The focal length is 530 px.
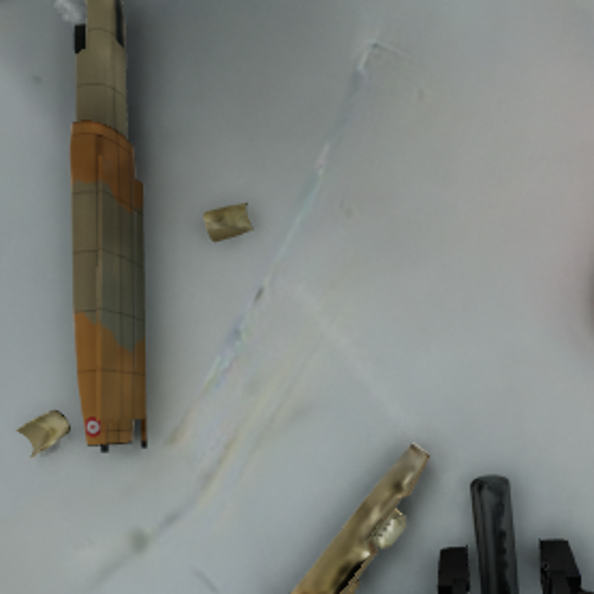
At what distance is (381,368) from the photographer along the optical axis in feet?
0.578

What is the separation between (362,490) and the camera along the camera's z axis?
169 millimetres

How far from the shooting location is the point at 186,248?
0.686ft

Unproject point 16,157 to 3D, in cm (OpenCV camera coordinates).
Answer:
(-9.3, -4.5, 23.9)

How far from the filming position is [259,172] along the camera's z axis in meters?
0.207

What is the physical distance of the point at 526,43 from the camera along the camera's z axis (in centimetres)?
18.5

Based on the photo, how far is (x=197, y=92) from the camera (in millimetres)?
221

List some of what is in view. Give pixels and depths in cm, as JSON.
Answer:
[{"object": "black pen", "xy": [492, 528], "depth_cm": 14.5}]

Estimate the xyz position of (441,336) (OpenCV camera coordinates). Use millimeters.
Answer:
(50, 14, 172)

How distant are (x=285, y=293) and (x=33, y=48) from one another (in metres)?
0.133

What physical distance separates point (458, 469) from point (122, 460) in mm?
116

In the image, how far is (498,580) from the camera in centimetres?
14.2

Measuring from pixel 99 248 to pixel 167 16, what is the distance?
0.313 feet

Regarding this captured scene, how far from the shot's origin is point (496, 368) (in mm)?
163

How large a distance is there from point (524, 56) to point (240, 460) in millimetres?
170
